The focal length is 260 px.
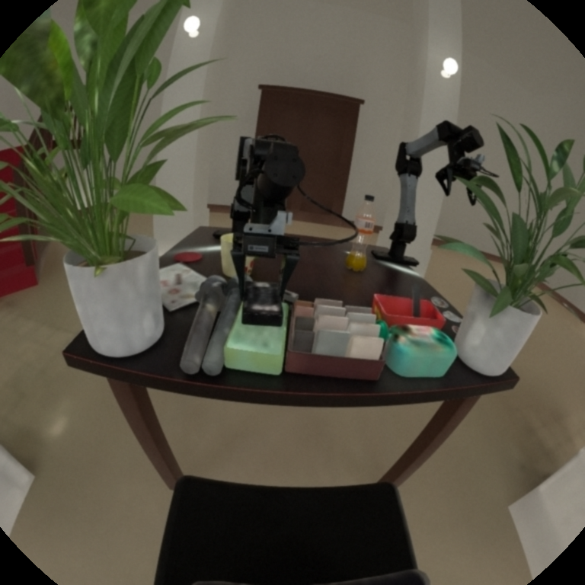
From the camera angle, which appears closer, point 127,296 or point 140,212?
point 140,212

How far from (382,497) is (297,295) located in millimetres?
472

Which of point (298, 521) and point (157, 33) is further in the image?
point (298, 521)

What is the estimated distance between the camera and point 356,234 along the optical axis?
390 mm

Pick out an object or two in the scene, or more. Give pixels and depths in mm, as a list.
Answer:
- potted plant [490, 334]: 358 mm
- tea sachet [362, 345]: 349 mm
- black flat case [262, 308]: 359 mm
- reddish-brown tray [295, 357]: 353 mm

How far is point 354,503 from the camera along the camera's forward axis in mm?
367

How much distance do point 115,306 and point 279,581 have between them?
48.9 cm

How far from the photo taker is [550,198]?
8.76 inches

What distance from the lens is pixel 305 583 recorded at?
8.59 inches

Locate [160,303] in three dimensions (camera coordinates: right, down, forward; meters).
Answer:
(-0.209, 0.018, 0.373)

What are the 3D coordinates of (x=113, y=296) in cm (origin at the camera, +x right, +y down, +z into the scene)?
(-23.1, 0.5, 28.0)

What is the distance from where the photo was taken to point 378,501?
369 millimetres

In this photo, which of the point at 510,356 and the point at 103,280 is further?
the point at 510,356

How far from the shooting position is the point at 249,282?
0.430m

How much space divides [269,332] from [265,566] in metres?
0.404

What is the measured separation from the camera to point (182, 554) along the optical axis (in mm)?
233

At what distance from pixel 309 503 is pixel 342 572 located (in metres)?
0.154

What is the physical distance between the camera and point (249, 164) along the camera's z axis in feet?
1.253
